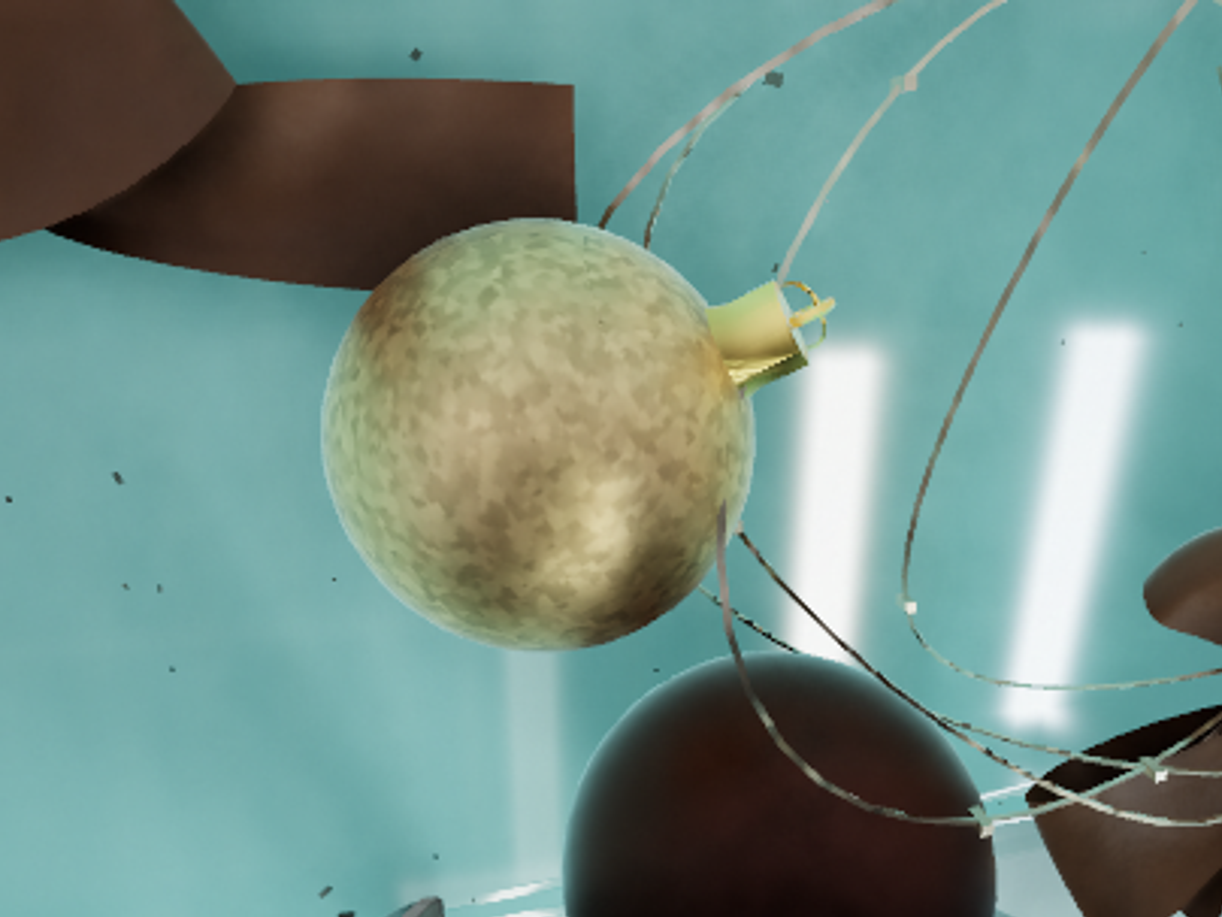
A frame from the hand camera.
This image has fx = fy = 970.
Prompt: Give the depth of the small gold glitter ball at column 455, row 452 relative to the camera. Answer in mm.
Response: 71 millimeters

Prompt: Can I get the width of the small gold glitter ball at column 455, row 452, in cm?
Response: 3.6 centimeters

